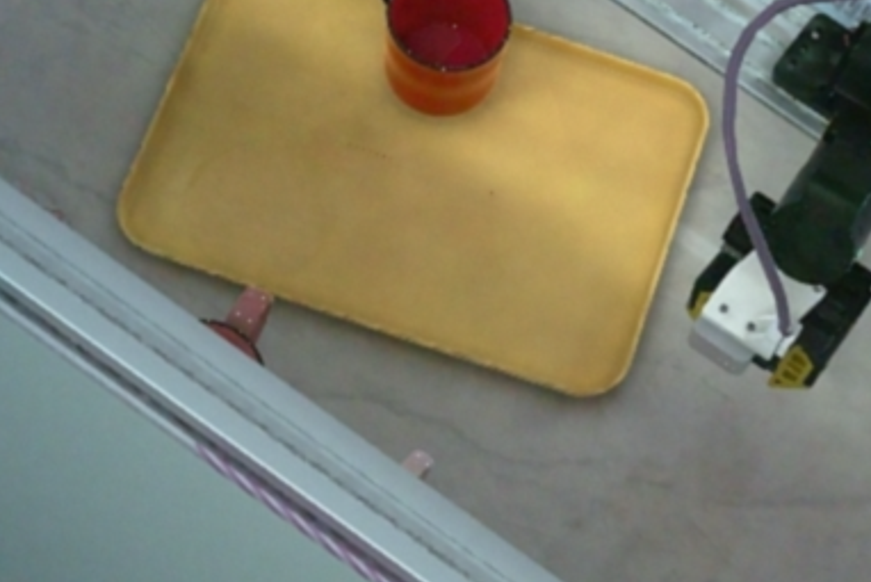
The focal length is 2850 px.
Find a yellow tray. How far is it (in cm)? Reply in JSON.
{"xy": [277, 42], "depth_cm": 209.6}
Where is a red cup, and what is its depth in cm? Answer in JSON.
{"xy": [441, 26], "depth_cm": 211.6}
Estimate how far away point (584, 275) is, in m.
2.054
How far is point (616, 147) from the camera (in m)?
2.103
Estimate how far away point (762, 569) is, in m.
1.984
